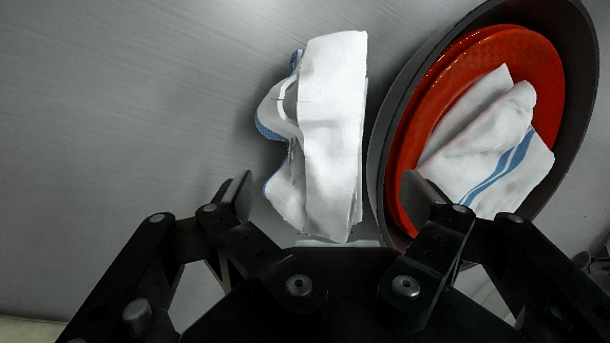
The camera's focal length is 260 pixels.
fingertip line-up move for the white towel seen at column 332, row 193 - Right by 1 cm, down by 2 cm
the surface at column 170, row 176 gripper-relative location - Left by 12 cm, down by 2 cm, forward by 4 cm
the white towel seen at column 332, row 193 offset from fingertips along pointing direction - 1 cm
